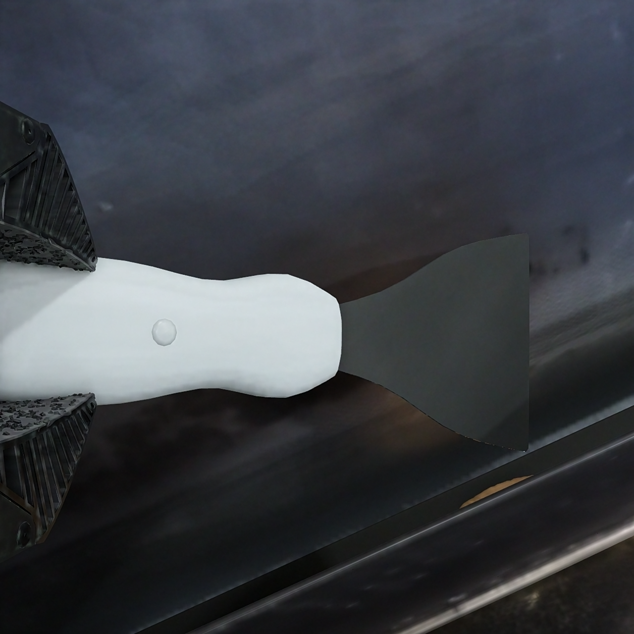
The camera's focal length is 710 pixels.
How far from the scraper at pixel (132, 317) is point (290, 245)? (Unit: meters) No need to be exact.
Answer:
0.16
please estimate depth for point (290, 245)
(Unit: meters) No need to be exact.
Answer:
0.34
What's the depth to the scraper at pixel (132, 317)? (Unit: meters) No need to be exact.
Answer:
0.19
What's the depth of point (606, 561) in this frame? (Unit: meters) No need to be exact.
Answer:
0.29
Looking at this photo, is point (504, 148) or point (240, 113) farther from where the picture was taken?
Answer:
point (504, 148)
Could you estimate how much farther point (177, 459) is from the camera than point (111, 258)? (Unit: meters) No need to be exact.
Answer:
0.10
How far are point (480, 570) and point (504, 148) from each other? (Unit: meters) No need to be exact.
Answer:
0.20
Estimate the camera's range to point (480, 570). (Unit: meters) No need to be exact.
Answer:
0.28
